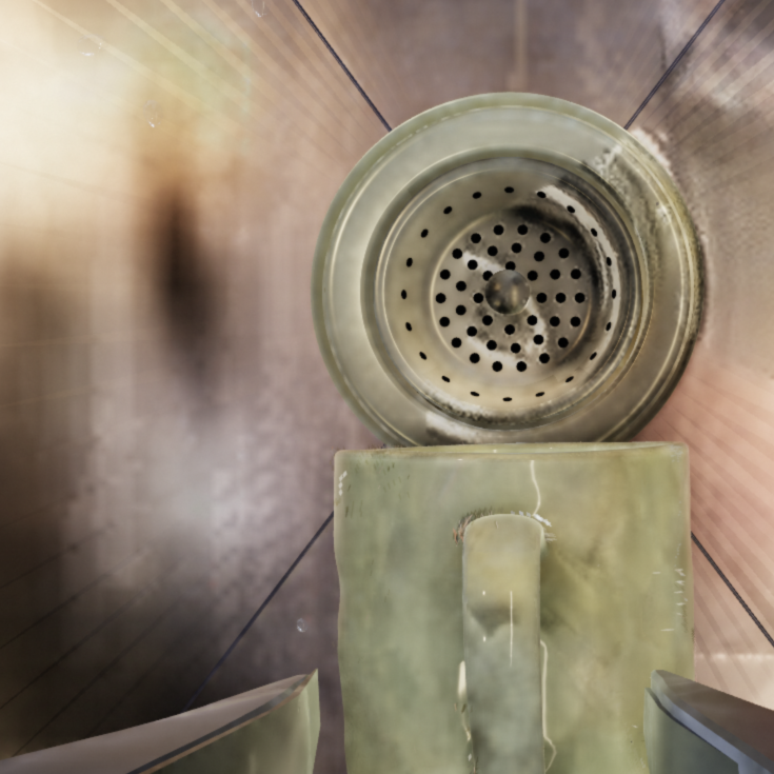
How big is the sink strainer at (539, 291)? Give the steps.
Real span ≈ 8.1 cm
Endpoints: (372, 291), (642, 291)
Apparent span = 642 − 372 = 270 px
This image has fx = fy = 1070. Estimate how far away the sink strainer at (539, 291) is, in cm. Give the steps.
Depth = focal length × real span / apparent span = 1070 × 8.1 / 270 = 32.1 cm
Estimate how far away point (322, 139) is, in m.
0.320
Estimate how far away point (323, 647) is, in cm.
31.3
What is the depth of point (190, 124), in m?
0.322
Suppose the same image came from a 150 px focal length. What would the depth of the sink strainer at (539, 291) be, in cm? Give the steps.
Depth = focal length × real span / apparent span = 150 × 8.1 / 270 = 4.5 cm
